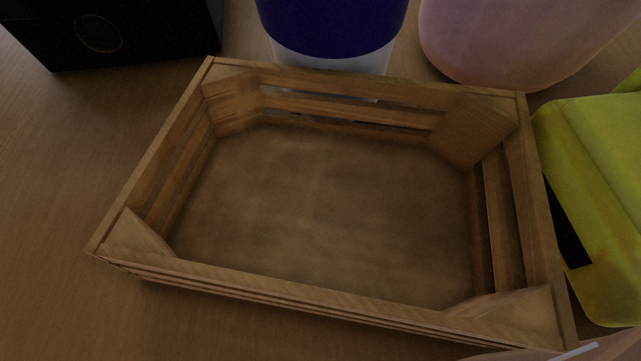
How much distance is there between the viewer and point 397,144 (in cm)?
18.4

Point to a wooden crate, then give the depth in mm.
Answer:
(244,227), 161 mm

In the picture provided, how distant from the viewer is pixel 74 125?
202mm

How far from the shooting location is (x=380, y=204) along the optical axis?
165 millimetres

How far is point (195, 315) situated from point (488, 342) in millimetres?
130

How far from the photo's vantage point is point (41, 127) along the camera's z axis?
0.663 feet

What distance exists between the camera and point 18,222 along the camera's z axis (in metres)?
0.170

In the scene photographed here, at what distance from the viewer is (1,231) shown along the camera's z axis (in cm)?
16.7

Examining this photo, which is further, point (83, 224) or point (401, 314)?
point (83, 224)

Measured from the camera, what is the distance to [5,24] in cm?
19.0

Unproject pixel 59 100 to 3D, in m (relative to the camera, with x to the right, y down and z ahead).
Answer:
(-0.191, -0.058, 0.213)

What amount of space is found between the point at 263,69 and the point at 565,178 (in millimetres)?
147

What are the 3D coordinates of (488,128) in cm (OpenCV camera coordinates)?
(8.3, -2.5, 14.4)

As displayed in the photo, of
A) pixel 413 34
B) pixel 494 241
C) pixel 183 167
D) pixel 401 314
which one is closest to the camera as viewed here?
pixel 401 314

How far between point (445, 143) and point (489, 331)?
0.342ft

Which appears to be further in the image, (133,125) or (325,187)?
(133,125)

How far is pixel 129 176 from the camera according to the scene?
0.598 feet

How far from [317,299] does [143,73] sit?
0.222m
